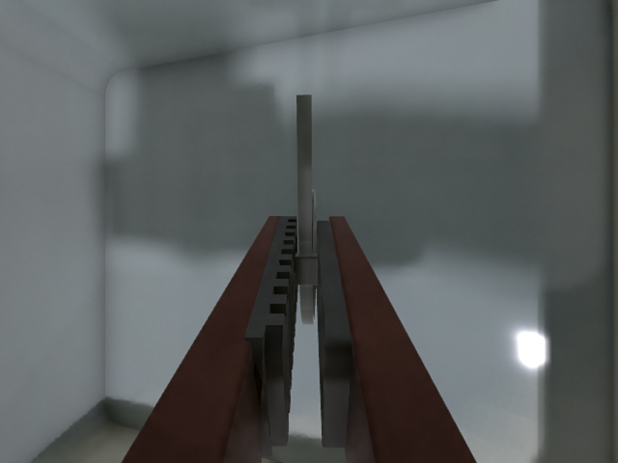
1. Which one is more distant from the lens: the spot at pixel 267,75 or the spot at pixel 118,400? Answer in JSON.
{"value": "spot at pixel 118,400"}
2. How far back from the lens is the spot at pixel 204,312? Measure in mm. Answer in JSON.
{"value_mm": 157}
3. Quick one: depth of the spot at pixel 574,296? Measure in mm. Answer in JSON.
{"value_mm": 113}
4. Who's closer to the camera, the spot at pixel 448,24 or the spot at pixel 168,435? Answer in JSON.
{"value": "spot at pixel 168,435"}
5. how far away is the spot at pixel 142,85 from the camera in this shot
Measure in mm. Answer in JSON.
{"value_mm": 169}
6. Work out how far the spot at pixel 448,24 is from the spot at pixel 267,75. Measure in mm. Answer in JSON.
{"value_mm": 85}
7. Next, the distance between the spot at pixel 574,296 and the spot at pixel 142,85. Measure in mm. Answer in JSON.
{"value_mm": 237}
